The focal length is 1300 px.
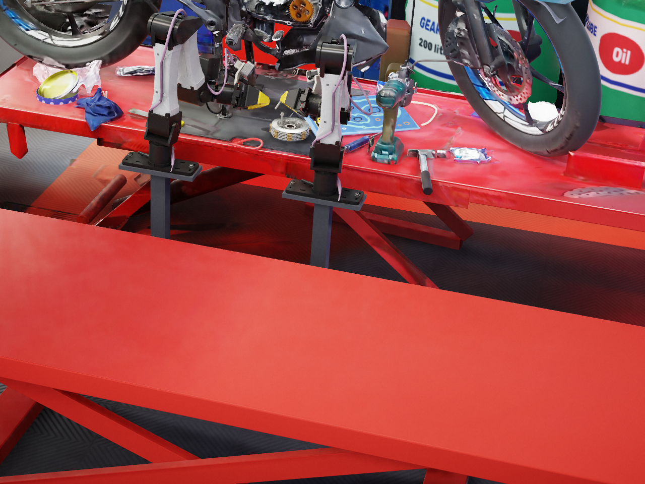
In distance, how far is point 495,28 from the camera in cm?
356.6

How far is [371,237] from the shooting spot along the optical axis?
3783 mm

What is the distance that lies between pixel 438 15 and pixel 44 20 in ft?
4.20

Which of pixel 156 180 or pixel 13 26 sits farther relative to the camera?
pixel 13 26

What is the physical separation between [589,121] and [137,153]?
48.14 inches

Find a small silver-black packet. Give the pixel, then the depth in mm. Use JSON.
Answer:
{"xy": [147, 72], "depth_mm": 4088}

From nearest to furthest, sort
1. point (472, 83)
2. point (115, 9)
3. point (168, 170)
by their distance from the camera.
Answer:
point (168, 170) < point (472, 83) < point (115, 9)

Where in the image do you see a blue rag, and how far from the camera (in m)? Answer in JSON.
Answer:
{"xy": [92, 106], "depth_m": 3.784}

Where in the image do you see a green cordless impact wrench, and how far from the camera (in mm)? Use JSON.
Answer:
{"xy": [385, 150], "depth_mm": 3627}

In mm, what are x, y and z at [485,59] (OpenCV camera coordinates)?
(448, -501, 3589)

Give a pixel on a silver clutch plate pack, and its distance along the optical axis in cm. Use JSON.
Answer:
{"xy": [291, 125], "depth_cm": 375.8}

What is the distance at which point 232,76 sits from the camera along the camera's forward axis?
13.512ft

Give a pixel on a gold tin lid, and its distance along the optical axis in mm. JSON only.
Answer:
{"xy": [70, 78], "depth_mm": 3901}

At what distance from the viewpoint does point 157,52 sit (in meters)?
3.38

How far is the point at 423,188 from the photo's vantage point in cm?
348.0

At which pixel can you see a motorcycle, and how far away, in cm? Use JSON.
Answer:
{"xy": [479, 84], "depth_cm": 384.3}

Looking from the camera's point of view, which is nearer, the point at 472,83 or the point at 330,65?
the point at 330,65

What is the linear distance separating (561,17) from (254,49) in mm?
1706

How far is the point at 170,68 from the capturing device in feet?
11.12

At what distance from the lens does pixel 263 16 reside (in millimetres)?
3715

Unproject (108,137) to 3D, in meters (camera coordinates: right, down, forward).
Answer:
(-0.619, -0.300, 3.767)

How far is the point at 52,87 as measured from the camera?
3899 millimetres

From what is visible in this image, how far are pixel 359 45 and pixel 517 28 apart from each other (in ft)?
3.08
